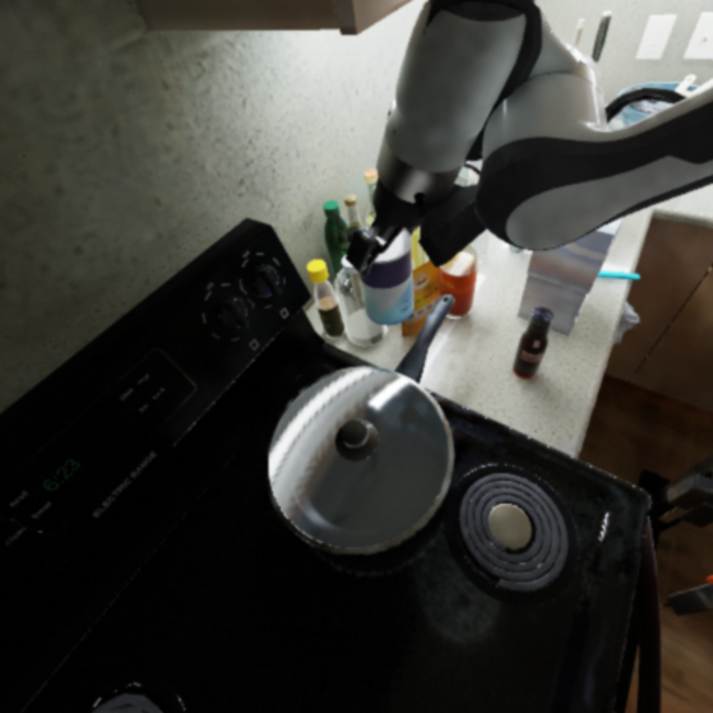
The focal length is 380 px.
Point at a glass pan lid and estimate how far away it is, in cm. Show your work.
Location: (351, 496)
Edge pixels: (264, 461), (453, 461)
Apparent size = 453 − 264 = 189 px
True size ≈ 26.8 cm
Depth = focal length × true size / apparent size = 380 × 26.8 / 189 = 53.9 cm
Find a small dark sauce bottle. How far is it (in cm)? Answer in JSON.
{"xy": [528, 346], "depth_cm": 65.9}
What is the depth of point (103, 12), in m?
0.42
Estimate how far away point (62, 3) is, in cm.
38.9
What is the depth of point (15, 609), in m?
0.42
